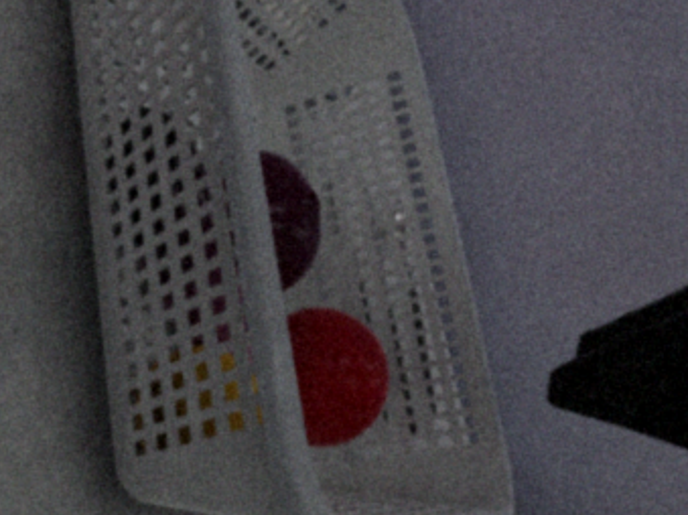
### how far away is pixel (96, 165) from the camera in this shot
32.2 centimeters.

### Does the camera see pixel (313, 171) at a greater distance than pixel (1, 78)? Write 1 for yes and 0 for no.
1

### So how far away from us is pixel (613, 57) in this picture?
87.3 centimeters.

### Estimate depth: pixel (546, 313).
85.0 centimeters.

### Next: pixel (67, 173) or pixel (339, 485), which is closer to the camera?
Pixel (67, 173).

